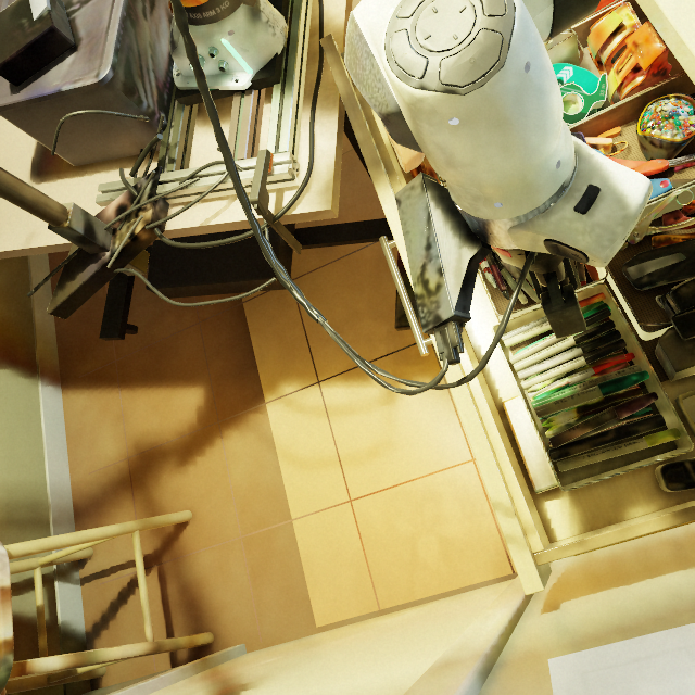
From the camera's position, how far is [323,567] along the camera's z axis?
1.552 m

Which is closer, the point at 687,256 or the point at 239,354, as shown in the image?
the point at 687,256

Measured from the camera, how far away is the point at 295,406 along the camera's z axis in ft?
5.607

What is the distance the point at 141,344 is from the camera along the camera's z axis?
199.1cm

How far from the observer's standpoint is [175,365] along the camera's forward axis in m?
1.915

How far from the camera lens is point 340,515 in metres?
1.572

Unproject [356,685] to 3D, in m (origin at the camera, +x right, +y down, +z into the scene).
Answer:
(0.010, 0.351, 0.590)

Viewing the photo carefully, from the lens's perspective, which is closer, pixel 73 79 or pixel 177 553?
pixel 73 79

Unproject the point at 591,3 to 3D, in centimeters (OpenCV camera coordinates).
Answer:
(15.5, -21.9, 36.2)

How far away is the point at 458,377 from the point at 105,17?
80.9 centimetres

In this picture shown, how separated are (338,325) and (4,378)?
1.129m

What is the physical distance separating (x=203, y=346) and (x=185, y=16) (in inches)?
58.65

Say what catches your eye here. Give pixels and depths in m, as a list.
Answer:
- wooden stool [61,672]: 1.500 m
- green marker [597,390]: 0.693 m
- packing tape holder [643,64]: 0.742 m

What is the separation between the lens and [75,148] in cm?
108.2

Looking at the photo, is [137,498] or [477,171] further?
[137,498]

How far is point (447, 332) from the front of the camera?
437mm

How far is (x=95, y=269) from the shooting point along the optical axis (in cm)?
99.6

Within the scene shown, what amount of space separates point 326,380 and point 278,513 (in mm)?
406
